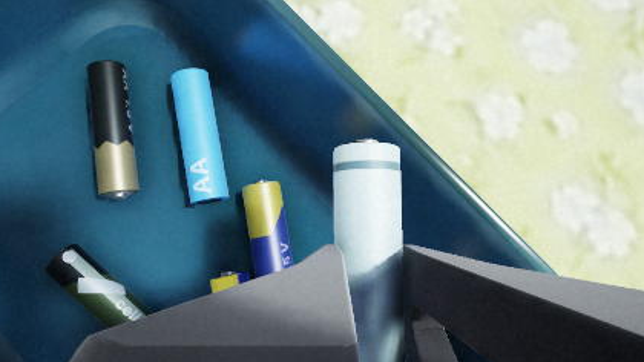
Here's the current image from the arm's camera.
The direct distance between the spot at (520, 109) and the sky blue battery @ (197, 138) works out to 5.0 inches.
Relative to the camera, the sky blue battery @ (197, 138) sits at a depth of 7.2 inches.
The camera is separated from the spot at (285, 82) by 6.7 inches.
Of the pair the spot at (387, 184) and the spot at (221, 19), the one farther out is the spot at (221, 19).
